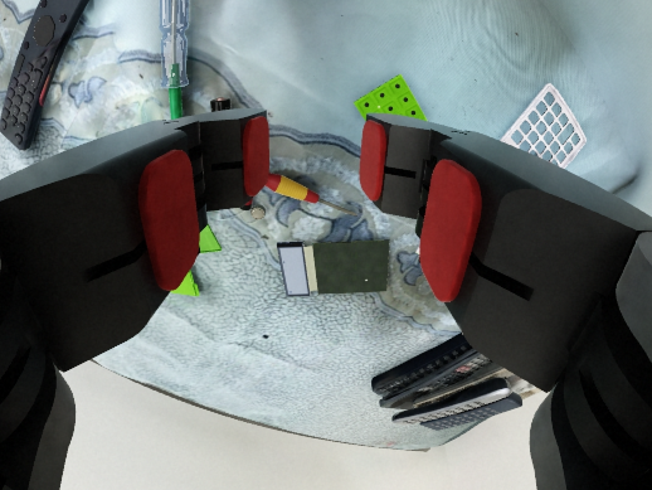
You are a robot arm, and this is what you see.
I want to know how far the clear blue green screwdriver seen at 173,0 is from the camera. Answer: It's roughly 14.0 centimetres from the lens.
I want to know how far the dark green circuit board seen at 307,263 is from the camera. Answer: It's roughly 27.6 centimetres from the lens.
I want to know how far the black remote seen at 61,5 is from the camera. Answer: It's roughly 12.9 centimetres from the lens.
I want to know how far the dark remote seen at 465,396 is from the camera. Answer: It's roughly 31.4 centimetres from the lens.
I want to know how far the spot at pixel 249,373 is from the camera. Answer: It's roughly 38.1 centimetres from the lens.
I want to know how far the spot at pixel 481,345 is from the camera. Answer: It's roughly 6.7 centimetres from the lens.
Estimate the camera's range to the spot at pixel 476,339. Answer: Maybe 6.8 centimetres.
